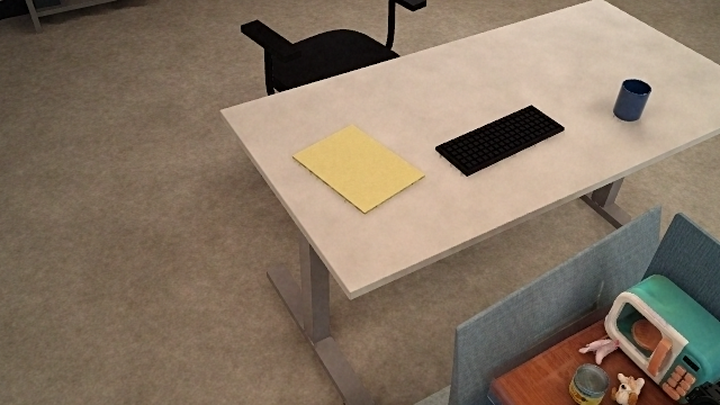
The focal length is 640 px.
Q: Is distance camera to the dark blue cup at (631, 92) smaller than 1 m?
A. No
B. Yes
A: A. No
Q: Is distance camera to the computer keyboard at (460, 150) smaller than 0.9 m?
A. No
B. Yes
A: A. No
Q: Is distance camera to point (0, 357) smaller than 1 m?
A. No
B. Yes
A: A. No
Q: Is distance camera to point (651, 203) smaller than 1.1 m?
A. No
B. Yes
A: A. No
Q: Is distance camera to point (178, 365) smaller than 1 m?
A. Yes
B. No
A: B. No
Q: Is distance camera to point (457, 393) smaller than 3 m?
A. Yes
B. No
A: A. Yes
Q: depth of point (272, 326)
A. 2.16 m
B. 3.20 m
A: A. 2.16 m
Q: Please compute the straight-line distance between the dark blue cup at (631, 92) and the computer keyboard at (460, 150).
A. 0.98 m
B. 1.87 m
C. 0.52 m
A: C. 0.52 m
